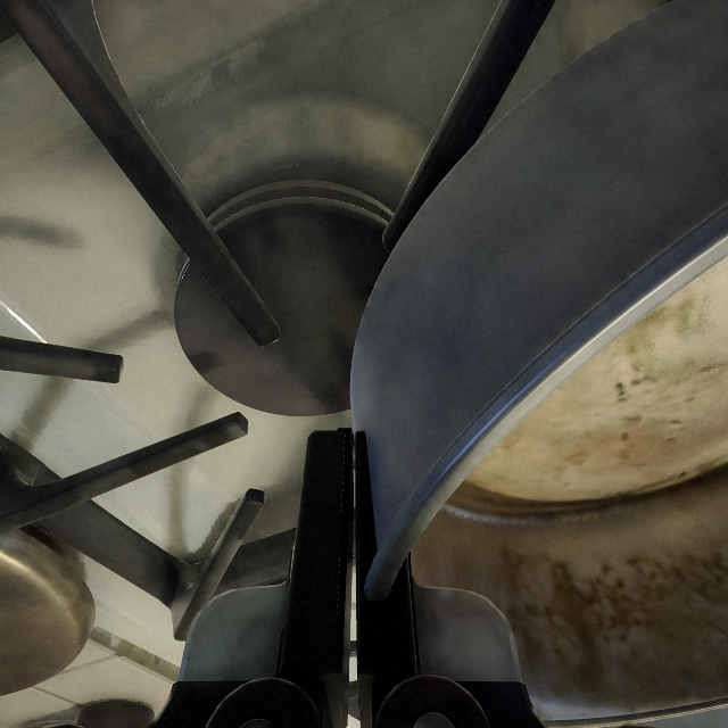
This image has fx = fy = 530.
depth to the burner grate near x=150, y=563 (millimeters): 233
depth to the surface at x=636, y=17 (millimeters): 132
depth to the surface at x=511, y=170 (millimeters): 68
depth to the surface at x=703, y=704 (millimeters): 129
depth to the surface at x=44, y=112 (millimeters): 134
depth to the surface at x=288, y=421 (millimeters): 232
